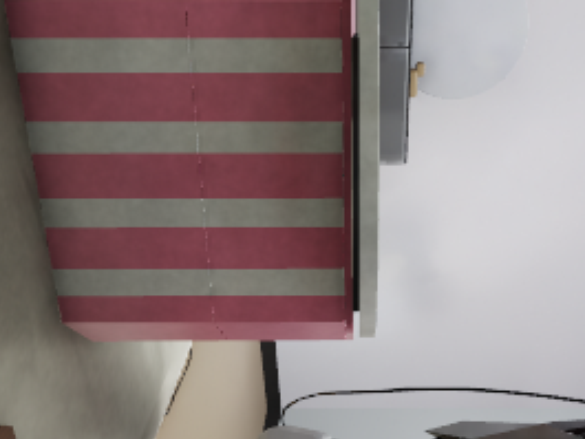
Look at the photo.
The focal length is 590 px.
* **pixel 87,380 depth value:** 0.33 m
* **the hat box at 204,95 depth from viewpoint:** 0.26 m
* **sensor-to-pixel 272,334 distance:** 0.31 m
* **closer one (pixel 294,336, pixel 305,25):** pixel 305,25
* **pixel 107,195 z-depth:** 0.28 m
* **pixel 307,170 depth:** 0.26 m
* **distance camera to pixel 107,230:** 0.28 m
